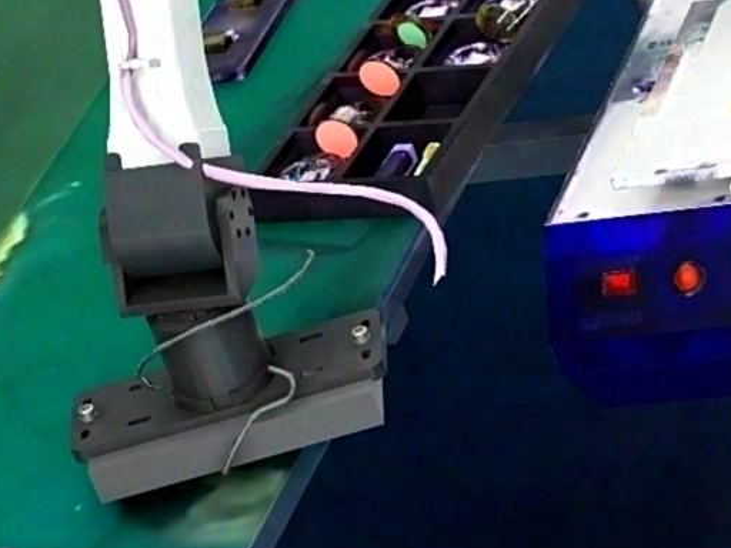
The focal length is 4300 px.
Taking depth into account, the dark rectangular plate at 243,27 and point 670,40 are 0.31 m apart.
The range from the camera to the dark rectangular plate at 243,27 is 3.12 m.
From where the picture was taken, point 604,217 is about 2.88 m away.
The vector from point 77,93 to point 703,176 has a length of 0.55 m.
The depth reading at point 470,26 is 2.97 m.
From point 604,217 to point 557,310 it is 0.07 m.
